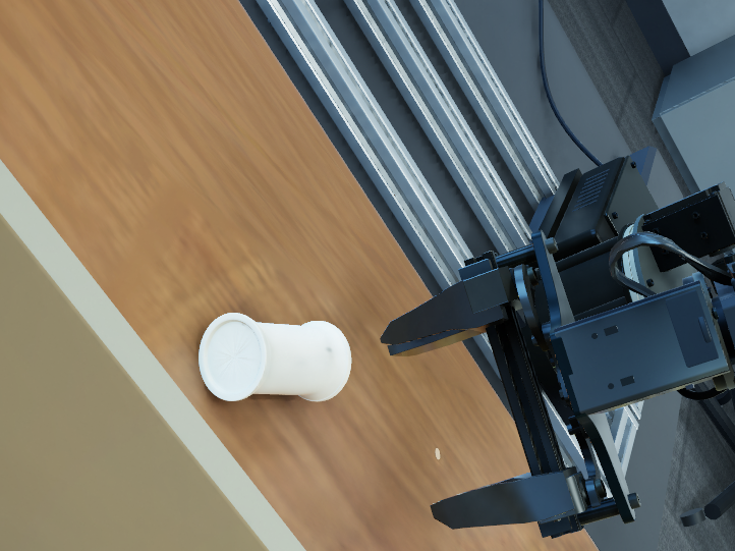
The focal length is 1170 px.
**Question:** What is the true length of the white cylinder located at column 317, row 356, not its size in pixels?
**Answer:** Roughly 6 cm

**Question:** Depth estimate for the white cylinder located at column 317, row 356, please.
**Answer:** Roughly 42 cm

